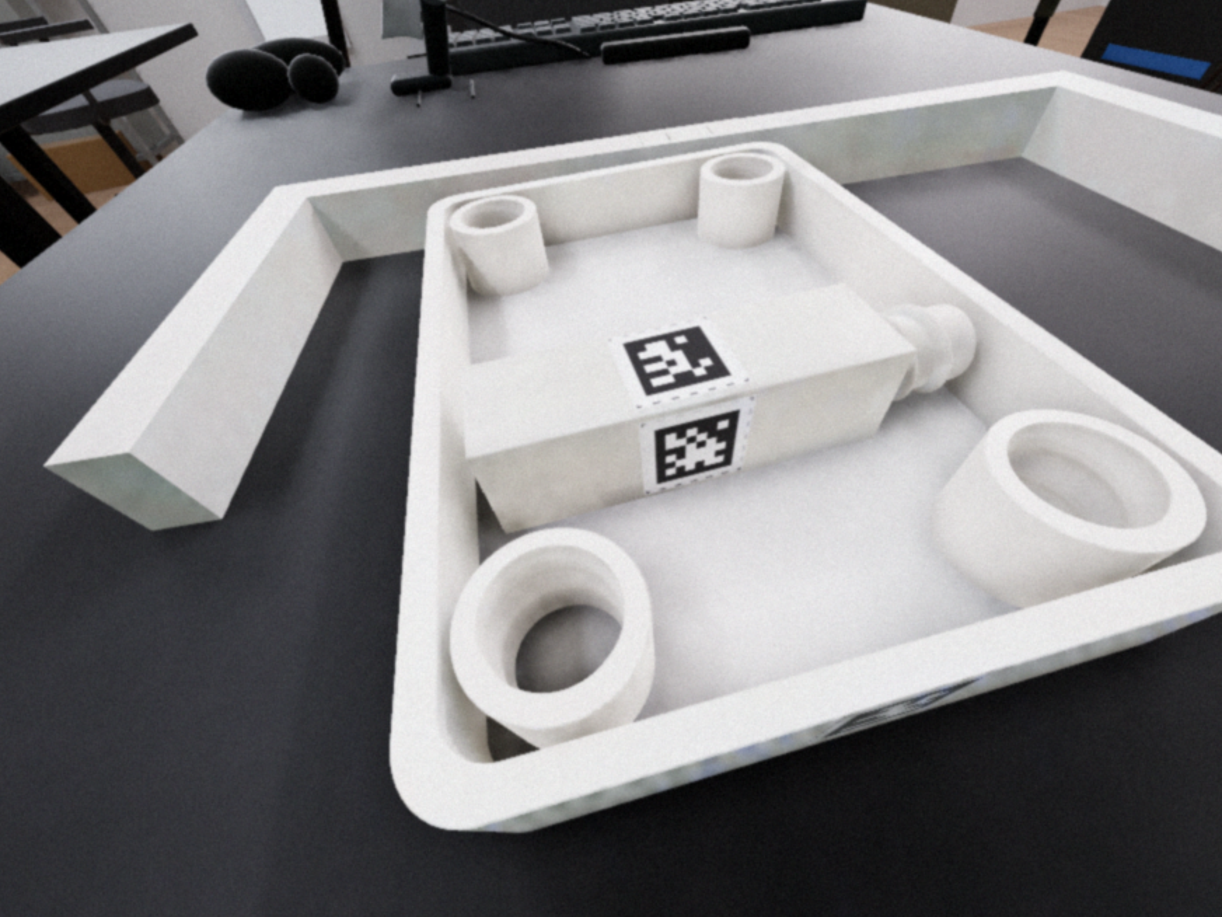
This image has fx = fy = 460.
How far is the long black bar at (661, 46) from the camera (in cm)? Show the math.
Real size: about 13.9 cm
Endpoints: (601, 54), (749, 36)
Apparent size = sqrt((749 - 601)^2 + (54 - 36)^2) = 149 px
Distance from the camera = focal length * real size / apparent size = 460 * 13.9 / 149 = 42.9 cm
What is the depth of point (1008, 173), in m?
0.233
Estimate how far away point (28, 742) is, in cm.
9.9
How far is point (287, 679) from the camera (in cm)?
10.3
